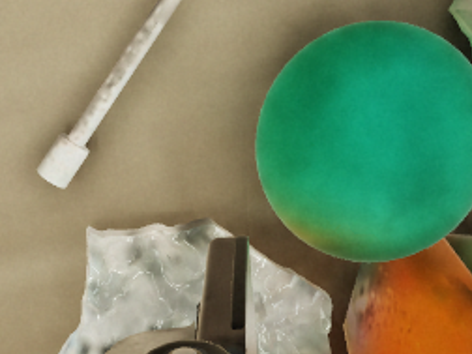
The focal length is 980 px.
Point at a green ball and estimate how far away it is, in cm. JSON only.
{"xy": [345, 162], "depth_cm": 21.9}
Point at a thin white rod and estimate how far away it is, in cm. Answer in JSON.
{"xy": [73, 147], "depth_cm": 23.4}
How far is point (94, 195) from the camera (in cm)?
24.8
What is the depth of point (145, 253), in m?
0.248
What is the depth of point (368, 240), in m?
0.230
